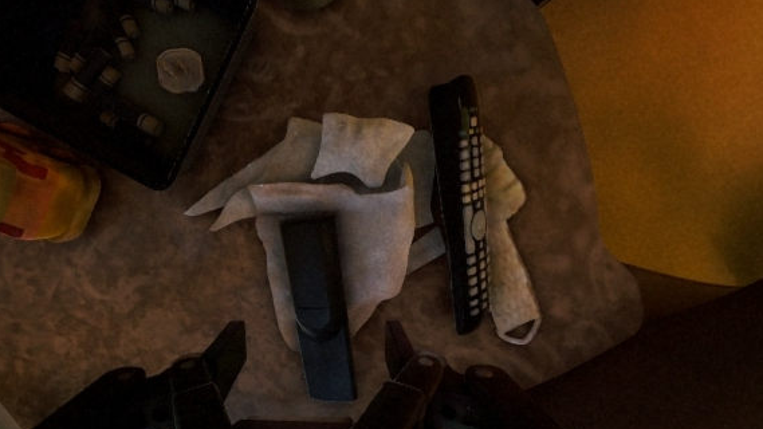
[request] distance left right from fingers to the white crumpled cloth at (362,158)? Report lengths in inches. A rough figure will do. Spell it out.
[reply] right: one inch
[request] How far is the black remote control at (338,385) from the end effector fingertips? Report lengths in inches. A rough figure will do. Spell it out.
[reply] seven inches
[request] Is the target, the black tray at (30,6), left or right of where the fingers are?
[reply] left
